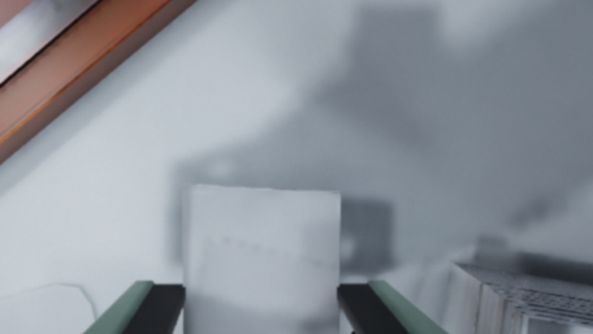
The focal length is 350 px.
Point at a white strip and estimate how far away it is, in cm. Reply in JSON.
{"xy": [232, 246], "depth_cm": 7.8}
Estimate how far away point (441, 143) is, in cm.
12.1
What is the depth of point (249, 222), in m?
0.078
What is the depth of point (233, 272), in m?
0.079
